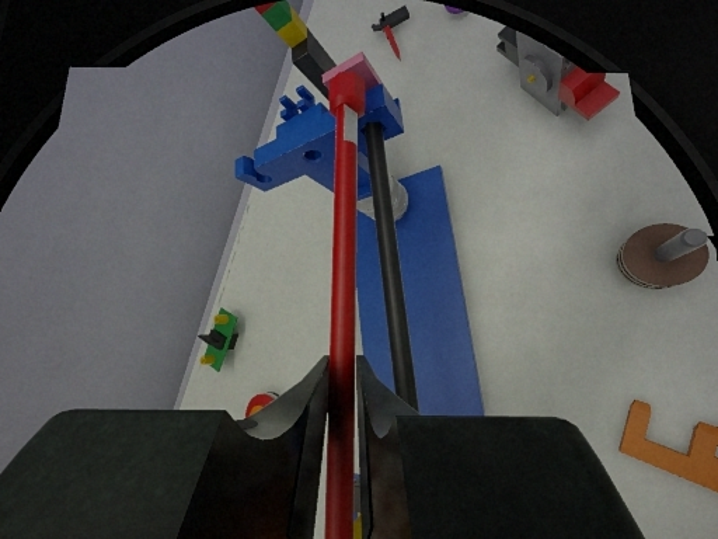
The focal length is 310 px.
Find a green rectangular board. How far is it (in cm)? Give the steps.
Location: (225, 320)
Edge pixels: (202, 364), (233, 314)
Size in pixels = √((233 − 202)² + (364 − 314)²) = 59 px
Real size ≈ 8.2 cm
Depth = focal length × real size / size in pixels = 310 × 8.2 / 59 = 43.1 cm
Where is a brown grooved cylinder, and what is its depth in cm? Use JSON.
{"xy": [686, 247], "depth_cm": 18.4}
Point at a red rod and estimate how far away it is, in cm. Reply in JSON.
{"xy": [345, 278], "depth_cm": 14.7}
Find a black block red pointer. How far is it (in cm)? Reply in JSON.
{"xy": [390, 23], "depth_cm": 40.1}
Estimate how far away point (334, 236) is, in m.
0.155
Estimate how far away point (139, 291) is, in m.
0.479
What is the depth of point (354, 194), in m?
0.160
